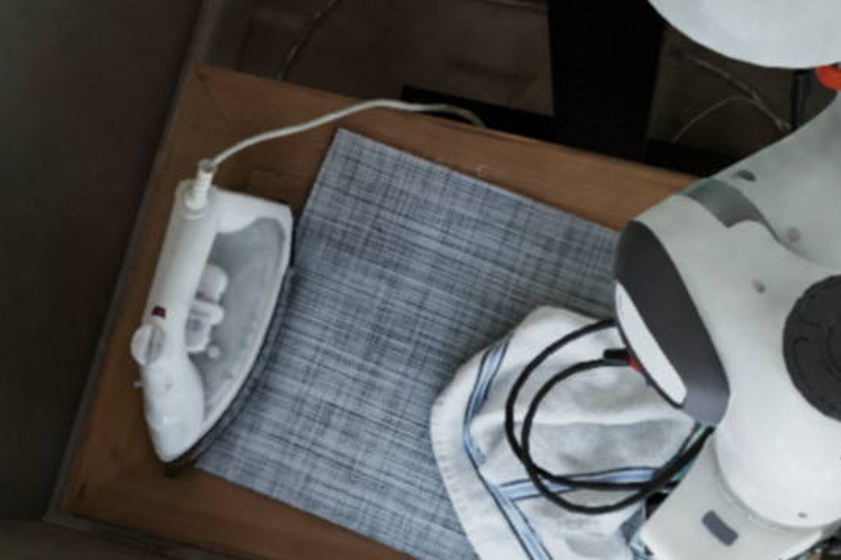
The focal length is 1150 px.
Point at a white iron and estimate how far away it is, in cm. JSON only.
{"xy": [186, 386], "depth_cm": 93.7}
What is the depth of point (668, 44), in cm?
166.4
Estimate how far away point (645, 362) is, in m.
0.591
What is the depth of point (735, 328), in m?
0.523
